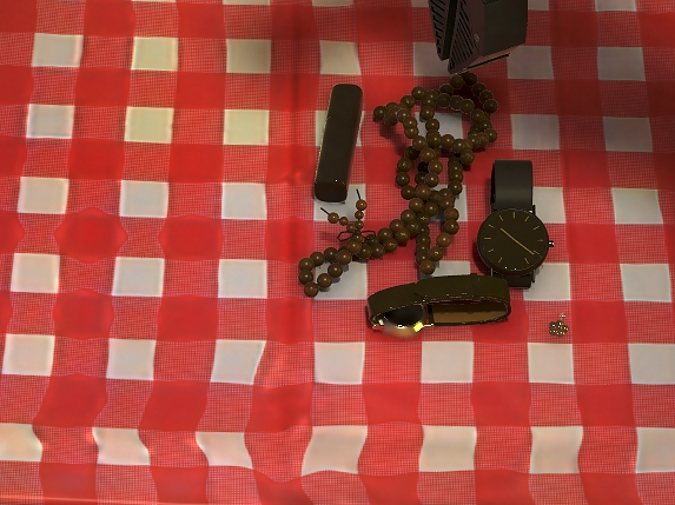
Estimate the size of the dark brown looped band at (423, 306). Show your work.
True size: about 7.1 cm
Endpoints: (369, 317), (508, 290)
Apparent size = sqrt((508 - 369)^2 + (317 - 290)^2) = 142 px
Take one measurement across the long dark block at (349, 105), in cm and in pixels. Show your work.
True size: about 1.8 cm
Endpoints: (328, 102), (362, 108)
Apparent size = sqrt((362 - 328)^2 + (108 - 102)^2) = 35 px
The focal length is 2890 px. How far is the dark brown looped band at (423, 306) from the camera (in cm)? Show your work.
Distance from the camera = focal length * true size / apparent size = 2890 * 7.1 / 142 = 144.5 cm
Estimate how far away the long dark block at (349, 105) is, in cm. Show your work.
Distance from the camera = focal length * true size / apparent size = 2890 * 1.8 / 35 = 148.6 cm
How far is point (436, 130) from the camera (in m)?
1.545
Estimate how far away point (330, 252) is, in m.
1.486
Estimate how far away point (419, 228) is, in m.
1.497
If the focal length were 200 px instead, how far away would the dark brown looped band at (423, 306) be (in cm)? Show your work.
Distance from the camera = focal length * true size / apparent size = 200 * 7.1 / 142 = 10.0 cm
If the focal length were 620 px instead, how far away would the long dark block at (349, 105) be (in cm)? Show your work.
Distance from the camera = focal length * true size / apparent size = 620 * 1.8 / 35 = 31.9 cm
